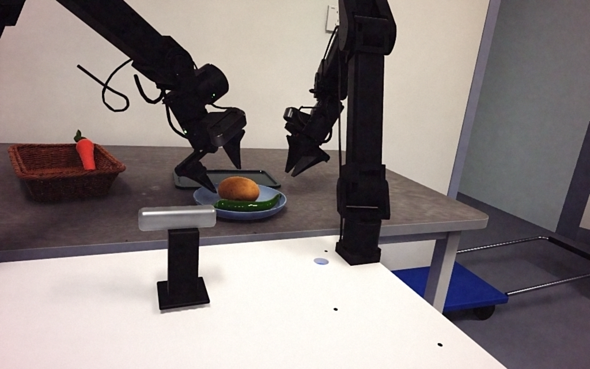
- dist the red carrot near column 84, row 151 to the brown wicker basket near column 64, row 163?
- In the real scene, the red carrot near column 84, row 151 and the brown wicker basket near column 64, row 163 are separated by 76 mm, point to point.
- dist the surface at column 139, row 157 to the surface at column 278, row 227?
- In the real scene, the surface at column 139, row 157 and the surface at column 278, row 227 are separated by 629 mm, point to point.
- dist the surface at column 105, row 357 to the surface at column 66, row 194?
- In the real scene, the surface at column 105, row 357 and the surface at column 66, row 194 are separated by 495 mm, point to point.
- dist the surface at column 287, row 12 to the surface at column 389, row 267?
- In the real scene, the surface at column 287, row 12 and the surface at column 389, row 267 are separated by 1270 mm, point to point.
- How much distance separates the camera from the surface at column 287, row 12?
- The surface at column 287, row 12 lies at roughly 1365 mm from the camera.
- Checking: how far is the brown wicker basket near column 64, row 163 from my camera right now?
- Judging by eye, the brown wicker basket near column 64, row 163 is 957 mm from the camera.
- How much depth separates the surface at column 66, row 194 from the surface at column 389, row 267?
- From the camera, the surface at column 389, row 267 is more distant than the surface at column 66, row 194 by 1143 mm.
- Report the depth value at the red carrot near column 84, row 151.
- From the lens, the red carrot near column 84, row 151 is about 931 mm away.
